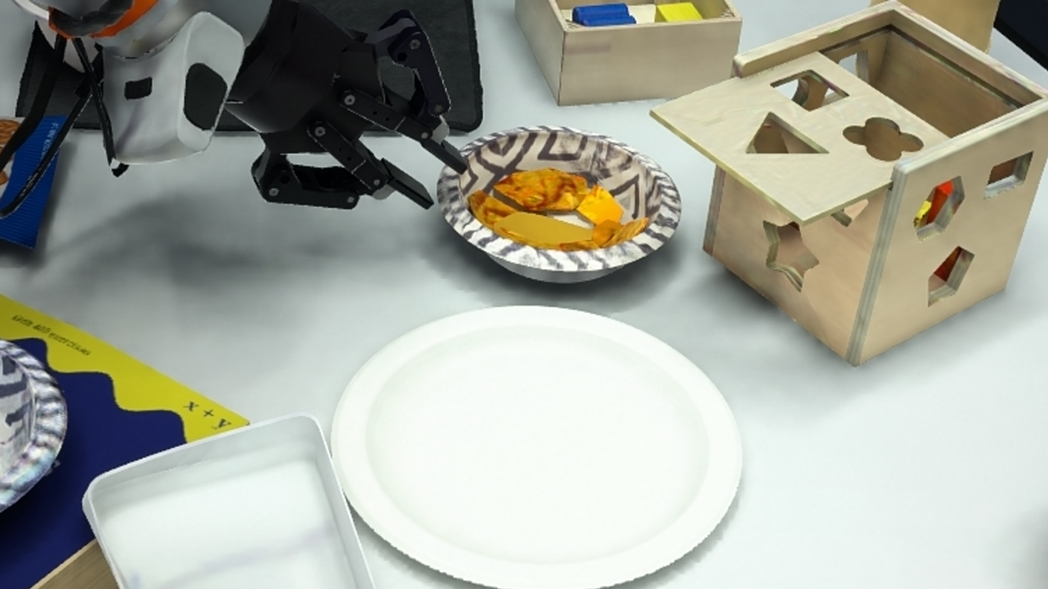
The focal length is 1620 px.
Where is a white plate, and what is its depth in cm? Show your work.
Pixel: (424, 448)
Endpoints: (331, 449), (742, 449)
Span in the image = 742 - 331 = 411 px
Actual span: about 22.1 cm
Depth = focal length * actual span / span in the image = 1620 * 22.1 / 411 = 87.1 cm
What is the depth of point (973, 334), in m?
1.01
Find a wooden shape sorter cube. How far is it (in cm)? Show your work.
Pixel: (745, 127)
Endpoints: (710, 256), (1036, 85)
Span in the image = sqrt((1036 - 710)^2 + (256 - 85)^2) = 368 px
Actual span: about 22.3 cm
Depth = focal length * actual span / span in the image = 1620 * 22.3 / 368 = 98.2 cm
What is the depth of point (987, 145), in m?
0.92
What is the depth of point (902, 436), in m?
0.93
